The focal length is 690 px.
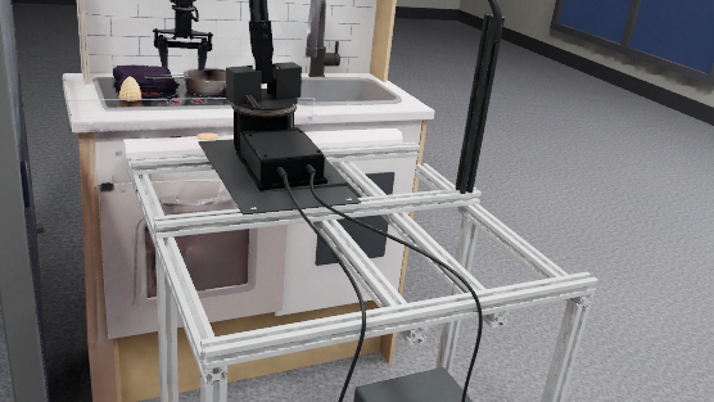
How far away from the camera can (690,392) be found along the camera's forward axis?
5.412 feet

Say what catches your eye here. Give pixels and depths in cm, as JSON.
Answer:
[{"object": "silver metal pot", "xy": [208, 86], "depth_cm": 129.4}]

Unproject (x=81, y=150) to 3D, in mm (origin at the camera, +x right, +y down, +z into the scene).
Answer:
(-448, -81, 1155)

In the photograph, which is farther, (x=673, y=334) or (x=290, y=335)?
(x=673, y=334)

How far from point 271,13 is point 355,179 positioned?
1.842 ft

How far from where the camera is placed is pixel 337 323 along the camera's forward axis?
0.68m

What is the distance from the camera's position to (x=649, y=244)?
2.40m

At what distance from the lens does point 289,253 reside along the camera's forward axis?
140.3 centimetres

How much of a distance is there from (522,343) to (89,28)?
4.101ft

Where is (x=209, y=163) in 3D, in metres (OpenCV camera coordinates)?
(-0.217, -0.055, 1.035)

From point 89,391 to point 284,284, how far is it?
18.83 inches

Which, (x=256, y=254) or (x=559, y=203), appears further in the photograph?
(x=559, y=203)

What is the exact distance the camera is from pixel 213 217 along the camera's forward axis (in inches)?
33.53

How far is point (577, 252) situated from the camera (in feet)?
7.51

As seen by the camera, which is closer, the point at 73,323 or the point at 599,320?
the point at 73,323

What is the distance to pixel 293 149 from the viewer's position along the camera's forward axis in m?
0.95

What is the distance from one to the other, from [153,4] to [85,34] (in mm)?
155

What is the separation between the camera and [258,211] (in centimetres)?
87.3
